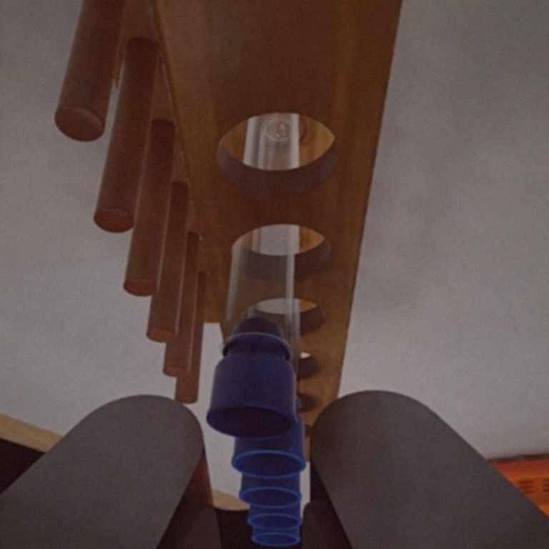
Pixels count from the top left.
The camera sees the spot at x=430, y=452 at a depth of 0.090 m.
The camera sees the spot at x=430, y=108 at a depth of 0.212 m.
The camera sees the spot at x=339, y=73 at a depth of 0.096 m.
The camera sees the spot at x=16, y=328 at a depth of 0.344 m.
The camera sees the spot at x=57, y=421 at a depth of 0.470 m.
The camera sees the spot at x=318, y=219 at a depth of 0.126 m.
